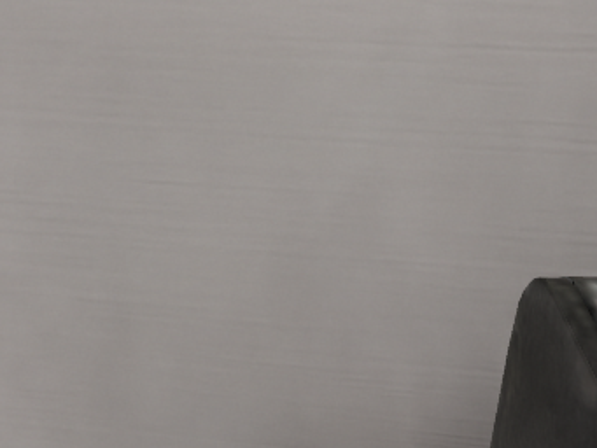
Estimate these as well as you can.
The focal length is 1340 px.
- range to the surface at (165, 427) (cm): 49.4
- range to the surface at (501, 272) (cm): 44.7
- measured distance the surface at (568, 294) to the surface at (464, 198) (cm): 35.7
